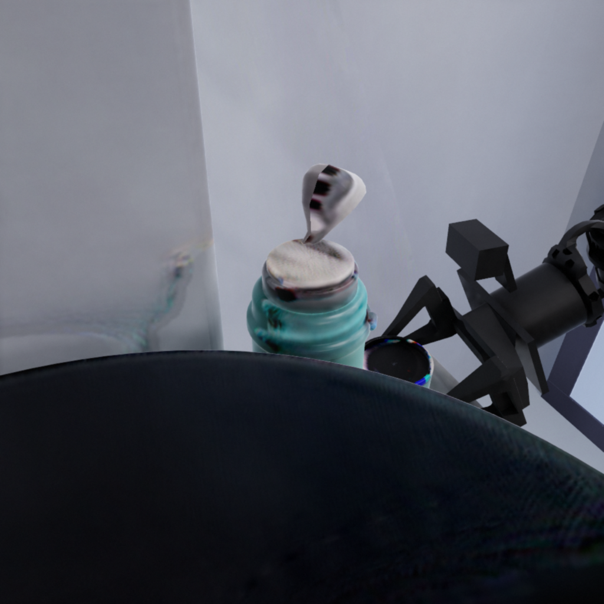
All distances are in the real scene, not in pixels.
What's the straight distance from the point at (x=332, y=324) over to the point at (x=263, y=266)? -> roughly 4.8 cm
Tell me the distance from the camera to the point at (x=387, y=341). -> Around 44.6 cm.
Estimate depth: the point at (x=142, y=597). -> Looks like 22.5 cm.
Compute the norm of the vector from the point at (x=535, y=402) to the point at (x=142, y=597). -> Somewhere around 168.2 cm.
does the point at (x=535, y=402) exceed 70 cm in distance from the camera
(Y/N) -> Y
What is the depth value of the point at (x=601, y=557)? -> About 18.2 cm from the camera.
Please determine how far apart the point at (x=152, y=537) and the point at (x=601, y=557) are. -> Roughly 18.2 cm in a straight line.
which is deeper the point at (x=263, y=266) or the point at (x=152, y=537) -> The point at (x=263, y=266) sits farther back.
